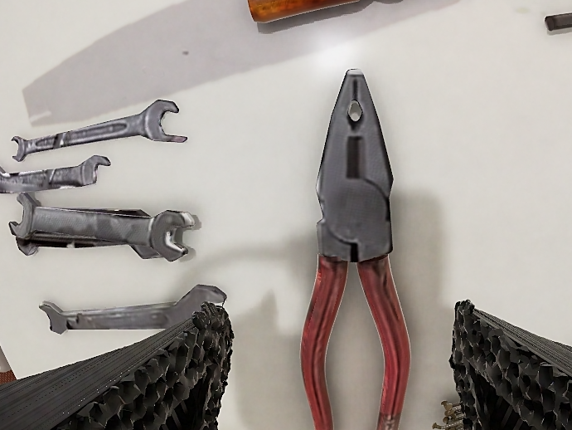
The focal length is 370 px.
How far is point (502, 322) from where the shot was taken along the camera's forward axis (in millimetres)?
71

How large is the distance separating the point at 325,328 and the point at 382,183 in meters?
0.068

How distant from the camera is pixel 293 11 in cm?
13.6

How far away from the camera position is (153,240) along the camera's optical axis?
16.4 centimetres

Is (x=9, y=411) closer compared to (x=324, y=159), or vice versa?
(x=9, y=411)

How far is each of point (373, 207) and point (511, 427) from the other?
9.9 centimetres

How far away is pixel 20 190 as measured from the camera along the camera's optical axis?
0.184 m

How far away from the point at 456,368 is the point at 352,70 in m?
0.113

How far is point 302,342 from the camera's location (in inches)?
6.45

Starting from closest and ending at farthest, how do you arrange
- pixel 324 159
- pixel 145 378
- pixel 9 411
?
pixel 9 411, pixel 145 378, pixel 324 159

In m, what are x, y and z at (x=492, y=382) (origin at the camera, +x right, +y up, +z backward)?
(0.043, -0.037, -0.064)

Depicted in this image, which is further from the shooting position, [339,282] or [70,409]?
[339,282]

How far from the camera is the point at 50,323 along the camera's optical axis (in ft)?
0.653

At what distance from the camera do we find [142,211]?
0.175m

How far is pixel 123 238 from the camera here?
0.549 ft

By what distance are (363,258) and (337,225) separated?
0.018m

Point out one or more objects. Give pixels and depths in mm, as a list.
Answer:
- grey spanner (122, 321): 187 mm
- red handled pliers (348, 235): 148 mm
- wrench (110, 229): 169 mm

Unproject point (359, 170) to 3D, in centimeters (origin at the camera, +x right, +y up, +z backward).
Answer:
(2.9, 1.8, -14.3)
